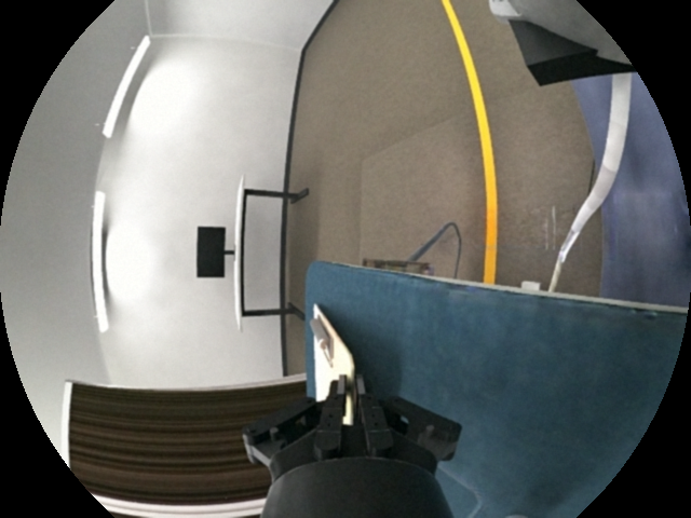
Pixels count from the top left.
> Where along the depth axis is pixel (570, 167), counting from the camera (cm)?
48.0 cm, roughly.
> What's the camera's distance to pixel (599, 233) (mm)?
414 mm or so.
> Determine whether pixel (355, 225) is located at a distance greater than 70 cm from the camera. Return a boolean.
True
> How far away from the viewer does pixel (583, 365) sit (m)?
Maybe 0.072 m.
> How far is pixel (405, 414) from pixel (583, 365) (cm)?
11.2 cm or so.
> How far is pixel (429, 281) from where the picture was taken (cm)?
Looks like 18.9 cm.
